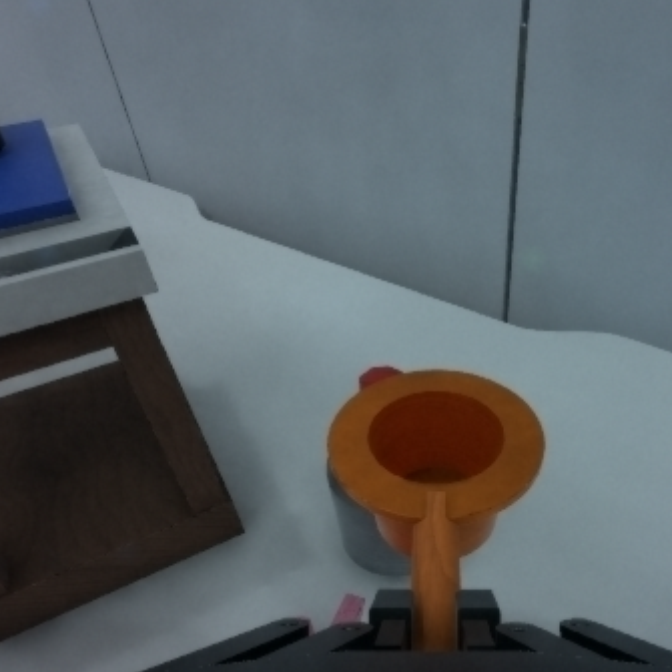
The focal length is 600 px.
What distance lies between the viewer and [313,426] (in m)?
0.325

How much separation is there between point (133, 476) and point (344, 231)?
0.272 metres

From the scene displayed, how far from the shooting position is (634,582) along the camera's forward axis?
21.9cm

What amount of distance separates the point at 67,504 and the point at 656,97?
0.327 meters

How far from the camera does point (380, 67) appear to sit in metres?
0.394

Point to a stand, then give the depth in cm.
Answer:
[91, 478], 28.3 cm

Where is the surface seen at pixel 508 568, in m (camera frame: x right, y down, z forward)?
(0.073, 0.099, 0.235)

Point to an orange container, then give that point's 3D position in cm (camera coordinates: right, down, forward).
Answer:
(432, 452), at (2.9, 3.4, 16.9)

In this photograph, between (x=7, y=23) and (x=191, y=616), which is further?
(x=7, y=23)

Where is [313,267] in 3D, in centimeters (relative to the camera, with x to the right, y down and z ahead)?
(-1.2, -4.7, 46.8)

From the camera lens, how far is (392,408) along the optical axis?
15.9 cm

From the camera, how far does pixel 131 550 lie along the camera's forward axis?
0.822 feet

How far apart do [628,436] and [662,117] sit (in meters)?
0.157

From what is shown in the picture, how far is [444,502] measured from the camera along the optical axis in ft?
0.417

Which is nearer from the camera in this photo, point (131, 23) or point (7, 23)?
point (131, 23)

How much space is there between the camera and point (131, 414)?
317 millimetres

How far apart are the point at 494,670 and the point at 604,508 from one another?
0.223 metres

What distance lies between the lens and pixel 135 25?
0.546 meters
